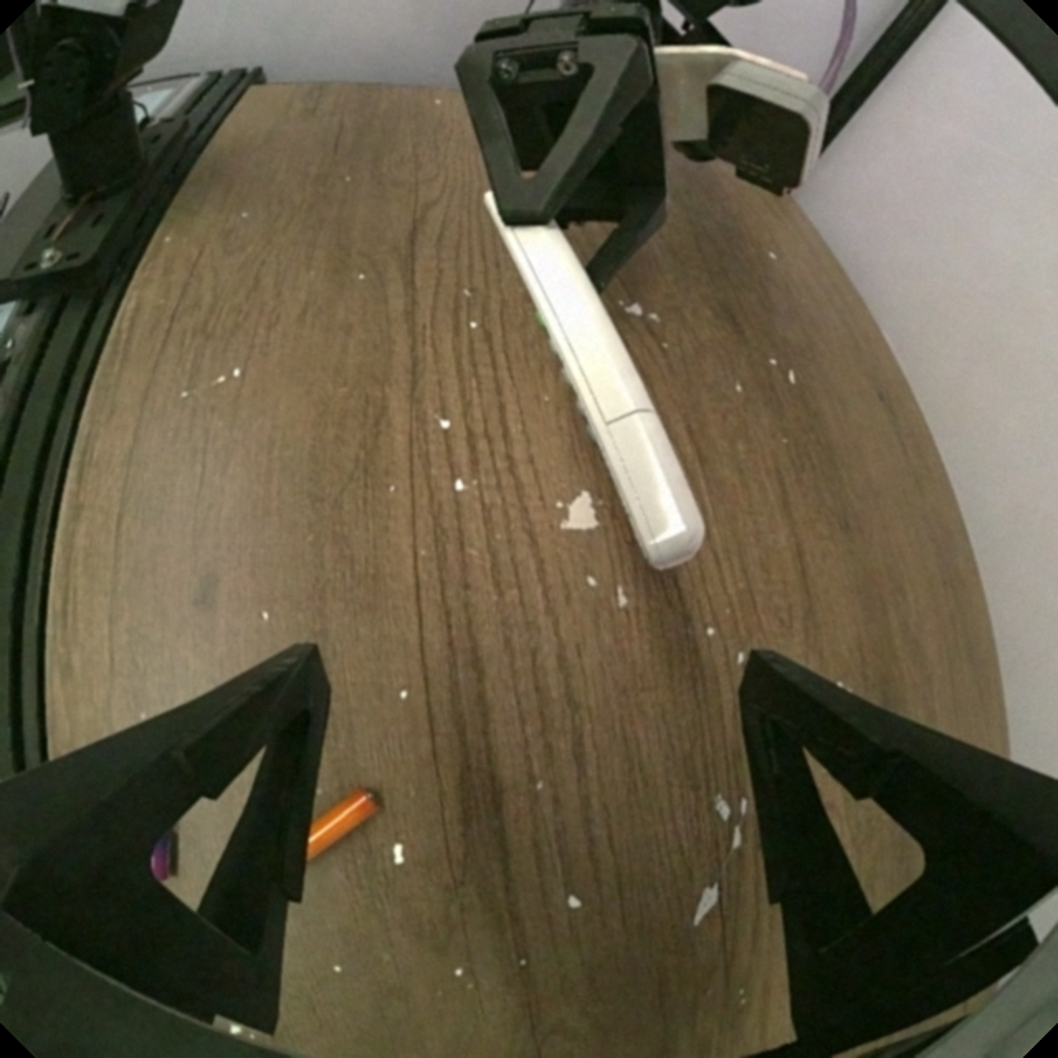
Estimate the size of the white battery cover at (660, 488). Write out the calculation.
Physical span ≈ 3.7 cm
Opposite edges: (630, 415), (690, 558)
Span in pixels = √((690 − 630)² + (558 − 415)²) = 155 px
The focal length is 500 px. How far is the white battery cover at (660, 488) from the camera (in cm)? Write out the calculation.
Distance = focal length × physical span ÷ span in pixels = 500 × 3.7 ÷ 155 = 11.9 cm
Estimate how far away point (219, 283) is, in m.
0.223
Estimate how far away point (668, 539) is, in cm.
11.0
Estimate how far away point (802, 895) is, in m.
0.062
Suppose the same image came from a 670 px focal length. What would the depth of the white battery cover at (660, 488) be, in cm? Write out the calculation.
Distance = focal length × physical span ÷ span in pixels = 670 × 3.7 ÷ 155 = 16.0 cm
